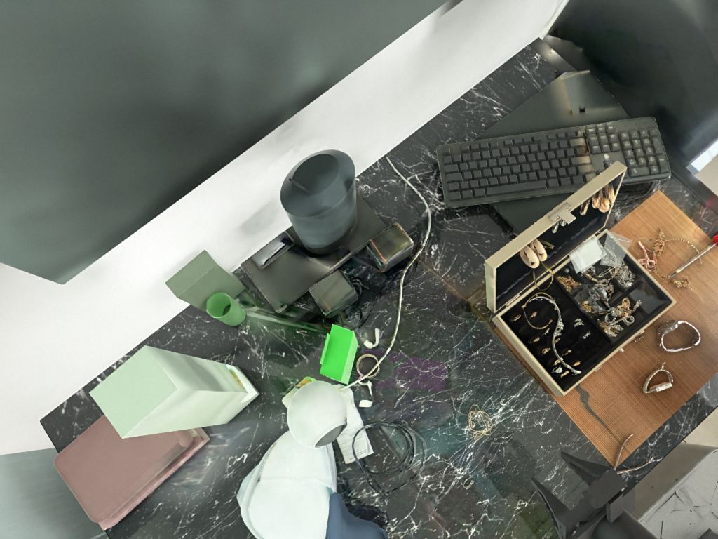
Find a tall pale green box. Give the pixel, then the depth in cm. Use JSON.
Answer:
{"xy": [151, 385], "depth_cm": 56.7}

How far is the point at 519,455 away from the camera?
0.885 meters

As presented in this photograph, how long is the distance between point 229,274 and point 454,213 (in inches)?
17.83

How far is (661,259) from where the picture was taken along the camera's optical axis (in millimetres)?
960

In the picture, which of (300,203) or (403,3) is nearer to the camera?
(403,3)

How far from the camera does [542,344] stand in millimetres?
906

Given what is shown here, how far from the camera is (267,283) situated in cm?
96.7

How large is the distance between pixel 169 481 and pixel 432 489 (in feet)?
1.543

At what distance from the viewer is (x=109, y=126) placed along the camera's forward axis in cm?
39.7

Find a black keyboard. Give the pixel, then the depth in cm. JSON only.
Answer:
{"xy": [636, 146], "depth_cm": 97.4}

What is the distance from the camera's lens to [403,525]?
34.06 inches

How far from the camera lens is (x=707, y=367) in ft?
2.971

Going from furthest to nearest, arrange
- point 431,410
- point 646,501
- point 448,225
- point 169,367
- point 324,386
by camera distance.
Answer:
point 646,501, point 448,225, point 431,410, point 324,386, point 169,367

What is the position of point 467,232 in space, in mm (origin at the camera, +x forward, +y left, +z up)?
(995, -215, 73)

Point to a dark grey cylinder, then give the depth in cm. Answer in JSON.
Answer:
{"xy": [322, 231], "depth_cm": 84.9}

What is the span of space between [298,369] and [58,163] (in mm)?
624

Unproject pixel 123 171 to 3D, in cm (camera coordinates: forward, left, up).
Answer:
(44.8, 21.1, 8.7)

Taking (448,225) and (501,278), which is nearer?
(501,278)

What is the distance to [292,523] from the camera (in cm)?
79.7

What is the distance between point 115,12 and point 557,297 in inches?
32.59
